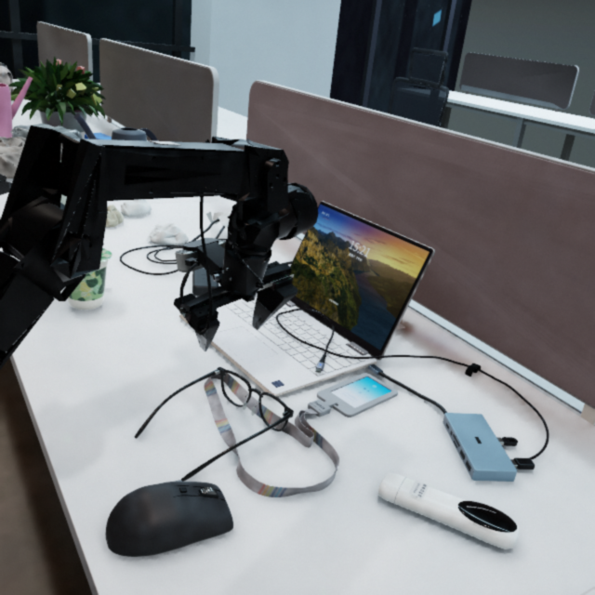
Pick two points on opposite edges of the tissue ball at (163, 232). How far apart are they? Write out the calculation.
Actual span ≈ 8.2 cm
Opposite edges: (150, 232), (185, 234)
Span in pixels = sqrt((185 - 150)^2 + (234 - 232)^2) = 35 px
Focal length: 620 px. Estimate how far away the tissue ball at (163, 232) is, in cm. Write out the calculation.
Distance from the camera = focal length * actual span / span in pixels = 620 * 8.2 / 35 = 145.3 cm
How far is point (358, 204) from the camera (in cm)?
133.1
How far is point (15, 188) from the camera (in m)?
0.524
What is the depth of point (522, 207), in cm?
97.5
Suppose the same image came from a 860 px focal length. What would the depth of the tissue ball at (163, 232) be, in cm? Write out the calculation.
Distance from the camera = focal length * actual span / span in pixels = 860 * 8.2 / 35 = 201.5 cm
